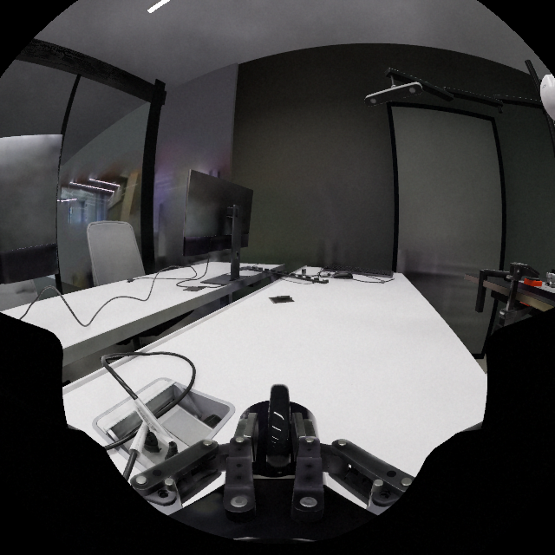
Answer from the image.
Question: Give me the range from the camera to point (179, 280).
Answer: 116.0 centimeters

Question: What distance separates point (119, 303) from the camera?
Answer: 72.5 centimeters

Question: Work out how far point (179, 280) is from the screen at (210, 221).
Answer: 39.4 centimeters

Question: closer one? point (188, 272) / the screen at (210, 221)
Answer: The screen at (210, 221)

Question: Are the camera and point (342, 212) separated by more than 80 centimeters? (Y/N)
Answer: Y

